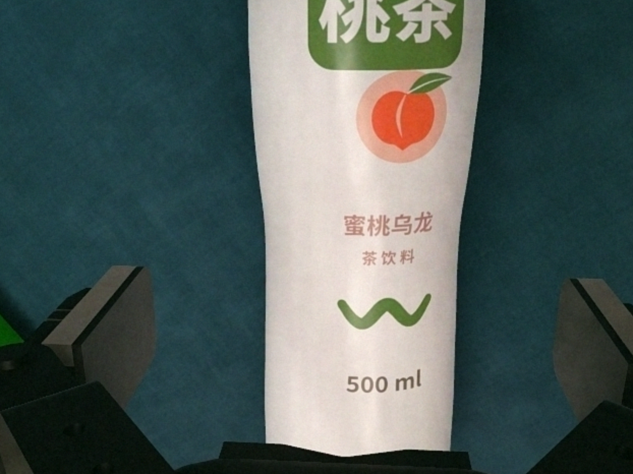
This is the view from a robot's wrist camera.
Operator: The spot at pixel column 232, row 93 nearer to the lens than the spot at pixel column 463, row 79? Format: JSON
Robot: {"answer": false}
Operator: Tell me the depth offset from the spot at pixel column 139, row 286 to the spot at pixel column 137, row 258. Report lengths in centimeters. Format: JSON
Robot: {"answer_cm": 11.8}
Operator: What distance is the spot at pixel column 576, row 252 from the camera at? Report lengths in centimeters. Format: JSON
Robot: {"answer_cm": 24.4}
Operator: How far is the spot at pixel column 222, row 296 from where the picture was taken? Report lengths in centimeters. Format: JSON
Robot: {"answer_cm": 26.0}
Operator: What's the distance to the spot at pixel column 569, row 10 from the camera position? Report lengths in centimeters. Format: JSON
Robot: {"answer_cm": 21.6}
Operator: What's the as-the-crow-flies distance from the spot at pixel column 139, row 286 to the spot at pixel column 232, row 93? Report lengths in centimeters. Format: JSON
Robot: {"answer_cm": 11.0}
